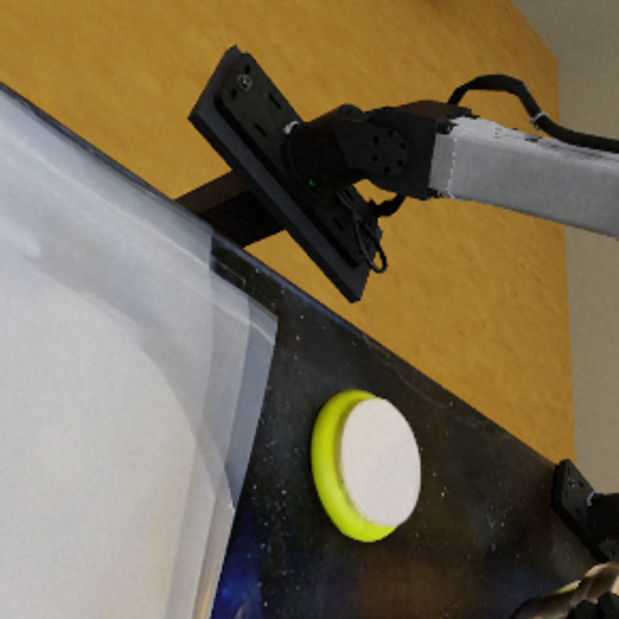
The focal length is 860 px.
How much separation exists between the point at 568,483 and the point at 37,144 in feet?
2.429

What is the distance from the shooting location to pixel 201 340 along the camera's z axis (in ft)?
2.097

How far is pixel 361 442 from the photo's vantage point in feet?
2.378

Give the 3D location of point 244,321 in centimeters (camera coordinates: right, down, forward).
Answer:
(-5.0, 1.2, 68.8)

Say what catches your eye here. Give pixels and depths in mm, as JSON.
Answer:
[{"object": "green white disc", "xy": [348, 442], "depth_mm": 712}]

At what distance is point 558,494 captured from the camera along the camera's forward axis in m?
1.020

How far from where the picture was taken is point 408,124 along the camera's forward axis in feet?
2.239

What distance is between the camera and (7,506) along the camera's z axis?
18.67 inches

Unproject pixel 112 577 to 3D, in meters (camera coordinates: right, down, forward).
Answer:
(-0.122, 0.166, 0.518)

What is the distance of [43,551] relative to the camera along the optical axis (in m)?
0.484

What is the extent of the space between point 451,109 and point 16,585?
47.8 centimetres

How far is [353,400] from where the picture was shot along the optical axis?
0.750m

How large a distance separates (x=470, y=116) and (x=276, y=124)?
0.547ft

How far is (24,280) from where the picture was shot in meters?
0.529
